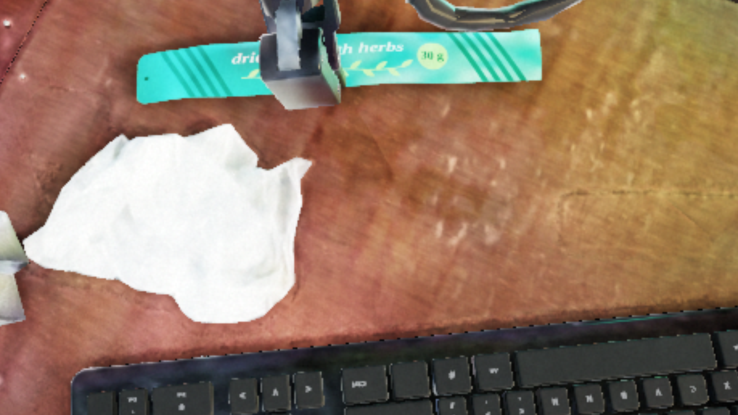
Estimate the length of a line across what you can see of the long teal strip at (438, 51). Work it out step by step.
Actual size: about 3.2 cm
Endpoints: (438, 33), (440, 83)
Size in pixels = sqrt((440 - 438)^2 + (83 - 33)^2) = 50 px
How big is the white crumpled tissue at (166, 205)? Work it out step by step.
Actual size: about 14.4 cm
Endpoints: (75, 173), (292, 250)
Size in pixels = sqrt((292 - 75)^2 + (250 - 173)^2) = 230 px
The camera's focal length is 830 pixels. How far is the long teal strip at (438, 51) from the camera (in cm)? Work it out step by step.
Distance from the camera = focal length * actual size / size in pixels = 830 * 3.2 / 50 = 53.1 cm
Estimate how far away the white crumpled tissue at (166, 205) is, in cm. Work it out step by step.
Distance from the camera = focal length * actual size / size in pixels = 830 * 14.4 / 230 = 52.0 cm
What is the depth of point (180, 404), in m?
0.47
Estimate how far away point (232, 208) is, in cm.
50.2
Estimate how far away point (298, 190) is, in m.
0.51
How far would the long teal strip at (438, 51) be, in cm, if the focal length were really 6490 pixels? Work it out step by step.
Distance from the camera = focal length * actual size / size in pixels = 6490 * 3.2 / 50 = 415.4 cm
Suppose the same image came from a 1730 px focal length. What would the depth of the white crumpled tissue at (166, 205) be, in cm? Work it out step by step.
Distance from the camera = focal length * actual size / size in pixels = 1730 * 14.4 / 230 = 108.3 cm
